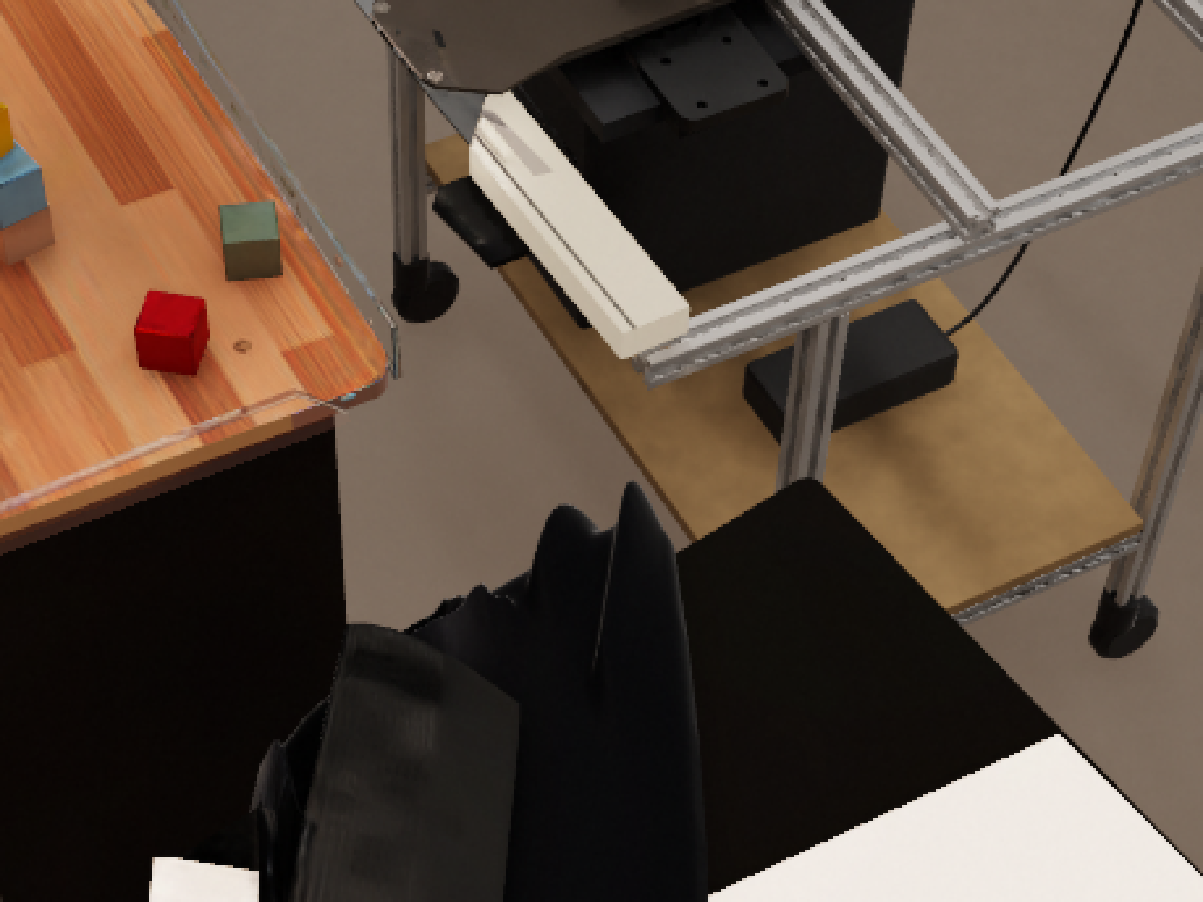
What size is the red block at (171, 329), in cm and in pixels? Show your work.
True size ≈ 4.0 cm
Opposite edges: (165, 372), (177, 293)
Size in pixels = √((177 − 165)² + (372 − 293)²) = 80 px
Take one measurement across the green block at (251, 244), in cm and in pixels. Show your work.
True size ≈ 3.9 cm
Opposite edges: (246, 202), (255, 277)
Size in pixels = √((255 − 246)² + (277 − 202)²) = 76 px
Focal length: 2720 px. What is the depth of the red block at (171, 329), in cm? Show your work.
Depth = focal length × true size / size in pixels = 2720 × 4.0 / 80 = 136.0 cm
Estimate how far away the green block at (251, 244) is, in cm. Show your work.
Depth = focal length × true size / size in pixels = 2720 × 3.9 / 76 = 139.6 cm
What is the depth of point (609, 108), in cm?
152.8
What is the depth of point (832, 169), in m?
1.91
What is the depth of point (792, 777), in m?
1.31
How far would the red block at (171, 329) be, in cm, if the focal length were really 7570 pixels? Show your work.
Depth = focal length × true size / size in pixels = 7570 × 4.0 / 80 = 378.5 cm
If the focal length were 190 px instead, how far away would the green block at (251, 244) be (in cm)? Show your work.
Depth = focal length × true size / size in pixels = 190 × 3.9 / 76 = 9.8 cm
